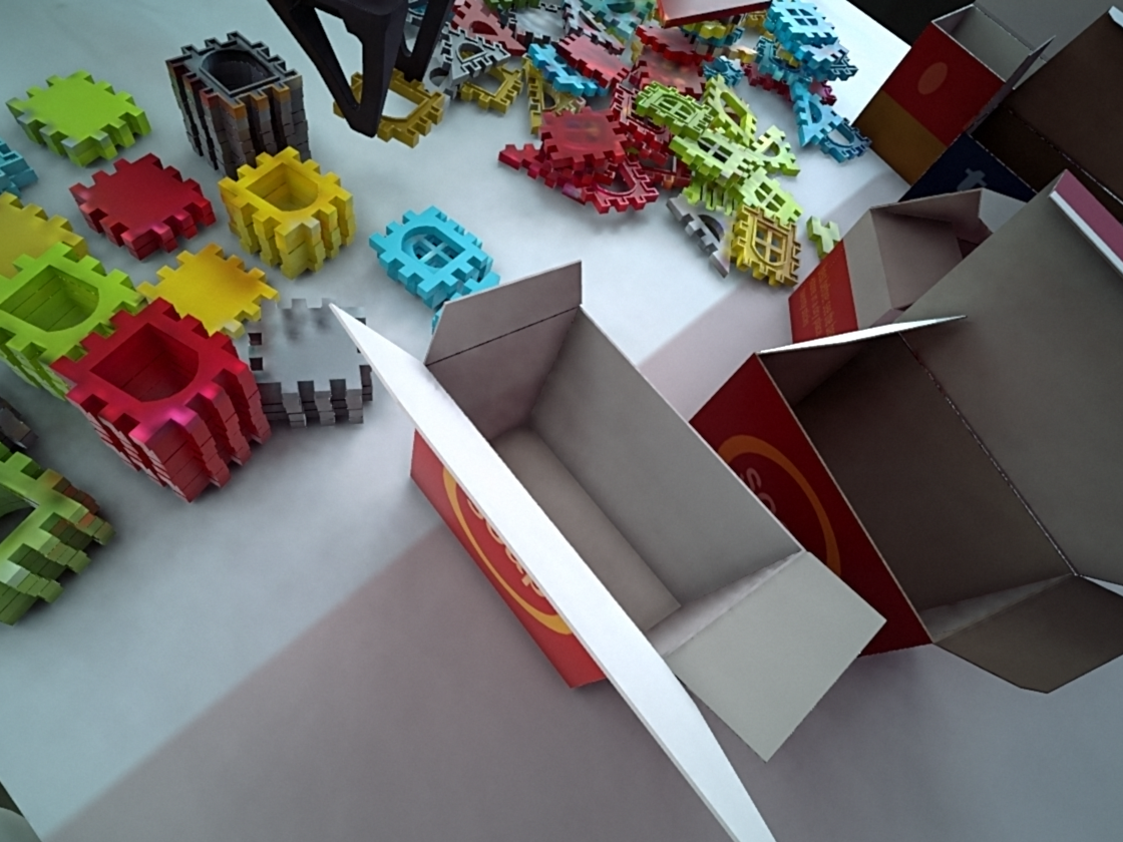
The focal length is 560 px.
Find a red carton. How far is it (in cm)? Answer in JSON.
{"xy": [528, 456], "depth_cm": 28.4}
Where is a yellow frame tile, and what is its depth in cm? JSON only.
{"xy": [432, 105], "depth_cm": 31.4}
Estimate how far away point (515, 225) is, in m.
0.353
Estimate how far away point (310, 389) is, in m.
0.250
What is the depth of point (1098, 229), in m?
0.175
